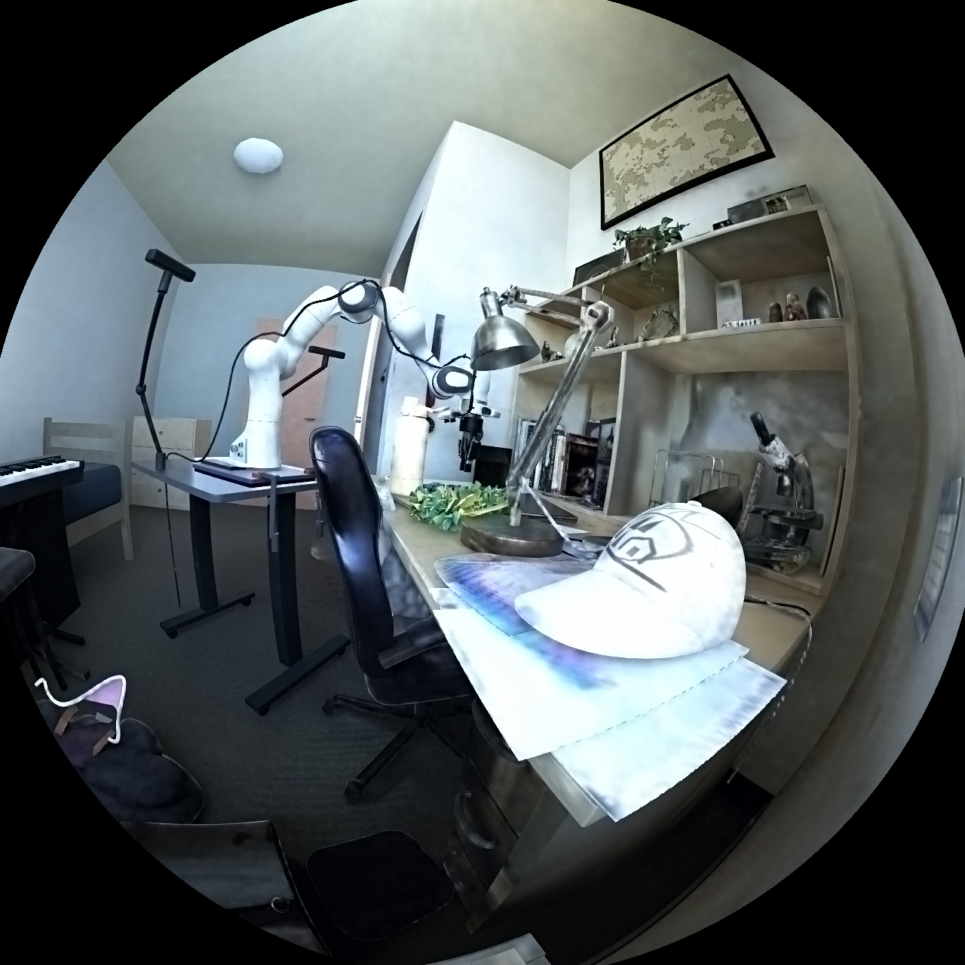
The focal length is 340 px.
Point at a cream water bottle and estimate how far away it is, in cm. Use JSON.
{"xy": [415, 442], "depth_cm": 85.3}
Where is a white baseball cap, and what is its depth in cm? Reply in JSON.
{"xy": [617, 609], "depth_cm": 23.5}
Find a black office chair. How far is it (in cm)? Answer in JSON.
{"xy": [421, 668], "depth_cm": 54.8}
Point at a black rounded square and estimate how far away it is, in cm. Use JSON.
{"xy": [410, 865], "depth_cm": 37.5}
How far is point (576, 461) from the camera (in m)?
1.152
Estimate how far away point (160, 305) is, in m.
0.454
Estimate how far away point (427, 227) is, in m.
1.209
